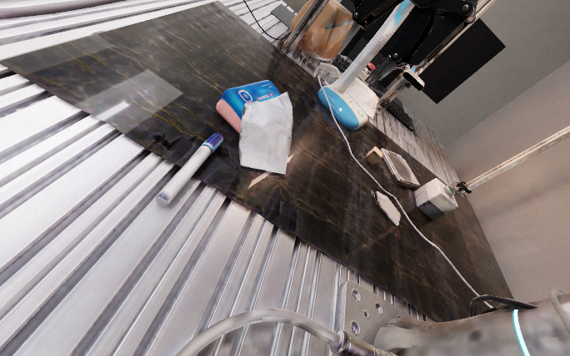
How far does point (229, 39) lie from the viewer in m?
0.658

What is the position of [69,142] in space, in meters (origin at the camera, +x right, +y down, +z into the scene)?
(-0.237, -0.039, 0.303)

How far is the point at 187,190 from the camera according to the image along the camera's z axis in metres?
0.347

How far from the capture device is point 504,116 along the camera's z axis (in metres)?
1.233

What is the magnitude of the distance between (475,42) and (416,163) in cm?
63.7

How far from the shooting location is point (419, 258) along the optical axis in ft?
1.831

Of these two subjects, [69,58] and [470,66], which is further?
[470,66]

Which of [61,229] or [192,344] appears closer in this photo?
[192,344]

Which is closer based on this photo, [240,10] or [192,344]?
[192,344]

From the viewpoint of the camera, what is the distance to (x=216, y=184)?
1.222 ft

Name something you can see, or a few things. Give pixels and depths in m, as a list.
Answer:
- keyboard [393, 111]: 1.077 m
- blue tissue pack [257, 117]: 0.434 m
- silver digital scale [402, 177]: 0.720 m
- flat whitish packet [383, 201]: 0.602 m
- white button box [439, 202]: 0.669 m

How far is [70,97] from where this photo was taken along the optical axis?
1.088ft

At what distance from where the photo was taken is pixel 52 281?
22.8 centimetres

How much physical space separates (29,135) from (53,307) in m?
0.176

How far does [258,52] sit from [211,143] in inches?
16.98

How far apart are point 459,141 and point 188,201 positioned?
1.534 m

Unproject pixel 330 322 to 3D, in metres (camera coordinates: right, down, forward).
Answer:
(0.061, 0.191, 0.347)

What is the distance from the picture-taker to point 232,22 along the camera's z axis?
2.388 feet
